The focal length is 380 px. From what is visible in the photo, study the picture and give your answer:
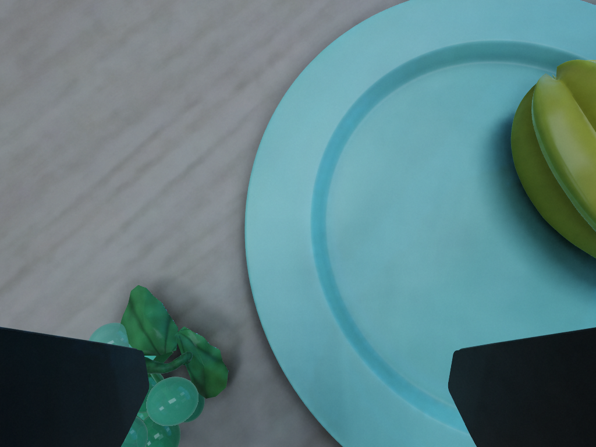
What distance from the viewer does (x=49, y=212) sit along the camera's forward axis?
191 millimetres

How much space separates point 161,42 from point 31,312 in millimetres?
153

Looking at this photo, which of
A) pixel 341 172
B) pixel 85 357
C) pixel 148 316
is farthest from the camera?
pixel 341 172

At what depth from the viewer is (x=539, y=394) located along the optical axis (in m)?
0.06

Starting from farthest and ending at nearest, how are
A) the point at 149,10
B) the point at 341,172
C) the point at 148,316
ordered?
the point at 149,10
the point at 341,172
the point at 148,316

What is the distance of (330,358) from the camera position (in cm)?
16.3

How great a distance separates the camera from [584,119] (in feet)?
0.48

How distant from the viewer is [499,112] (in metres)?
0.19

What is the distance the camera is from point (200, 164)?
0.20 meters

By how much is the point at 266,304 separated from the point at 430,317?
7.4 centimetres

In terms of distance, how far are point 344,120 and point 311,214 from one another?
0.163 feet

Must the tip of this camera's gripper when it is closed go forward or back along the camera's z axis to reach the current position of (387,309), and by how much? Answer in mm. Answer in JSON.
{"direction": "forward", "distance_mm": 80}

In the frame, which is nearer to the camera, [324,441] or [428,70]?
[324,441]

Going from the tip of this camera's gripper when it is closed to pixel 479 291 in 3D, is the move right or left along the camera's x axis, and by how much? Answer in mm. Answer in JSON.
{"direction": "right", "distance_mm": 82}

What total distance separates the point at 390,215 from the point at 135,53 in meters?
0.16

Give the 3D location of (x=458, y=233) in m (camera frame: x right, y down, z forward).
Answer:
(0.075, 0.004, 0.179)

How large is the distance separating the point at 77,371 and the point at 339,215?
0.13 metres

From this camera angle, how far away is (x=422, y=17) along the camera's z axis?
0.19 m

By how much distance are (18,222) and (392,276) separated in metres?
0.18

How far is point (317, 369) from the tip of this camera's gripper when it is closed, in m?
0.07

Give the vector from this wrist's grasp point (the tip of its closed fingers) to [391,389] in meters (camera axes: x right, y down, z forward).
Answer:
(0.039, 0.035, 0.067)

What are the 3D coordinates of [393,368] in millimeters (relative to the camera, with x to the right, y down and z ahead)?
(42, 64, 169)

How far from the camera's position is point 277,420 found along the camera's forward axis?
0.562 feet

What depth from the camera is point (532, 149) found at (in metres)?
0.17

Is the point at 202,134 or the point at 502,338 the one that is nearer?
the point at 502,338

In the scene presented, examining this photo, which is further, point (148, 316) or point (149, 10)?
point (149, 10)

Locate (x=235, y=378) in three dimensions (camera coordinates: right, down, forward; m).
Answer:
(-0.029, 0.071, 0.175)
